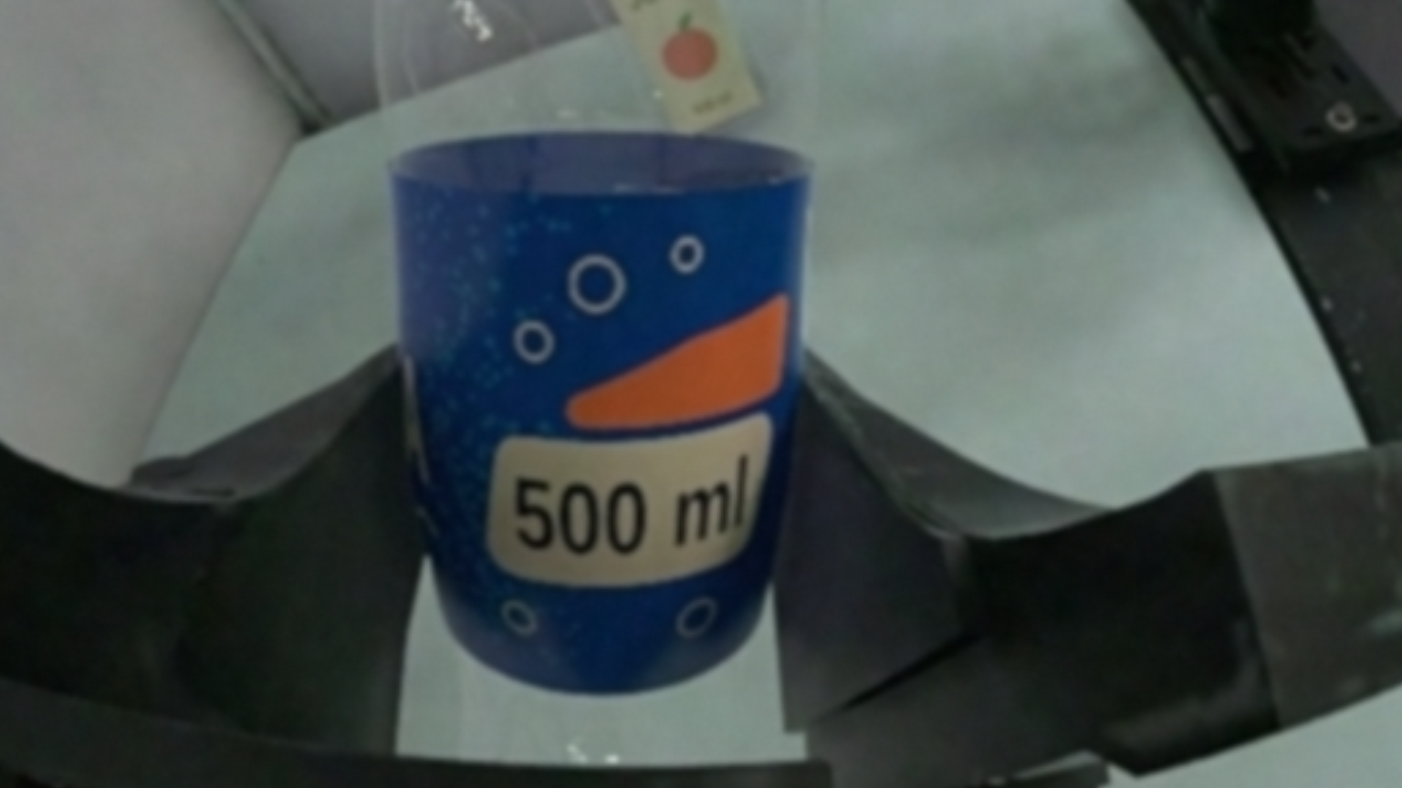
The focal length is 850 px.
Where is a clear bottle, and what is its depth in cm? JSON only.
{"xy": [609, 521], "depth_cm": 10.0}
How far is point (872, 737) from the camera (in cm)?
8.0
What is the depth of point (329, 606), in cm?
8.5
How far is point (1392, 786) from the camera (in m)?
0.157
